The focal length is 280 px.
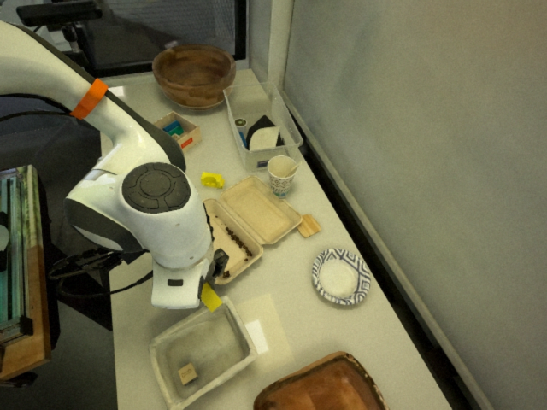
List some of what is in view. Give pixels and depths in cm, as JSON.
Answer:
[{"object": "beige takeout container", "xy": [234, 207], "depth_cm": 86.2}, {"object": "clear plastic bin", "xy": [261, 105], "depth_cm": 112.5}, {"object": "wooden bowl", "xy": [191, 77], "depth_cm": 118.1}, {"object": "patterned bowl", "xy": [330, 266], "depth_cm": 78.1}, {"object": "paper cup", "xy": [276, 172], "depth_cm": 89.5}]

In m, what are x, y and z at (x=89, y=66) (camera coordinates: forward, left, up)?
(1.113, 0.720, 0.543)

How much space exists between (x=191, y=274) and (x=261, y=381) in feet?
1.20

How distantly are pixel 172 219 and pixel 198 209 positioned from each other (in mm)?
40

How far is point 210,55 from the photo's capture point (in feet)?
3.74

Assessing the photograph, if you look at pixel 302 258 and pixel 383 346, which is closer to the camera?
pixel 383 346

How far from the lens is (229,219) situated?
81.1 centimetres

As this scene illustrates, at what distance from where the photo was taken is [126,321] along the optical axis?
2.184ft

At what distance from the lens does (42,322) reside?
65.0 centimetres

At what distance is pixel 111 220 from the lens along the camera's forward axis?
0.33 meters

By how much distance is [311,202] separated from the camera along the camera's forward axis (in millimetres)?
903

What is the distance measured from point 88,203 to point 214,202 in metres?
0.50

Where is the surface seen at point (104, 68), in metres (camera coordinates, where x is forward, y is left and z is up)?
(1.140, 0.676, 0.546)

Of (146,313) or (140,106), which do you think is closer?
(146,313)

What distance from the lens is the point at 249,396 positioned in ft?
1.97

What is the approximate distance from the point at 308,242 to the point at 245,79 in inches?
33.04

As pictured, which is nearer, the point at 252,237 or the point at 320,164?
the point at 252,237

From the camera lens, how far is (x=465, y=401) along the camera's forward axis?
2.575 ft
